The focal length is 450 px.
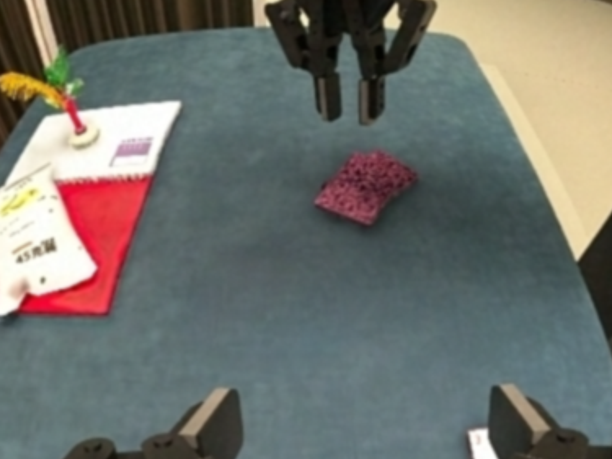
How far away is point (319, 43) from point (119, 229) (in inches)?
10.34

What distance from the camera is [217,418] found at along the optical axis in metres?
0.120

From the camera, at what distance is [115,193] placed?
0.462 metres

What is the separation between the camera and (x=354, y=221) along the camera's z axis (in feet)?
1.361

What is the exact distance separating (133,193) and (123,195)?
1.2cm

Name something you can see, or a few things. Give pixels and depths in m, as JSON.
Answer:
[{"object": "colorful ornament", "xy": [85, 136], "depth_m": 0.511}, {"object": "white snack bag", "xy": [28, 240], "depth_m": 0.390}]

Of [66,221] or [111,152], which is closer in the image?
[66,221]

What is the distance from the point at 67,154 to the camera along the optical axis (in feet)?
1.667

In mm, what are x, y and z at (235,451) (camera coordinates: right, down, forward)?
(-25, 71, 132)

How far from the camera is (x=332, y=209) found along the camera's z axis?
421mm

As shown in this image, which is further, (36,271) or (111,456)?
(36,271)

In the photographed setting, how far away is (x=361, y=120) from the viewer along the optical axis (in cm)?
33.4

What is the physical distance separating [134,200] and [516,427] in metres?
0.433

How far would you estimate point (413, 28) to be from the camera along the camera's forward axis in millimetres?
275

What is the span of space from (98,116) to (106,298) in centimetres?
30.2

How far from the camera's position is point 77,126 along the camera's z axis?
51.0cm

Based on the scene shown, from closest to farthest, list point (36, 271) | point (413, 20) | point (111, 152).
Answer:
point (413, 20) → point (36, 271) → point (111, 152)

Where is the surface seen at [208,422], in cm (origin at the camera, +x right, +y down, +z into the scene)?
(-2.9, 5.2, 11.4)
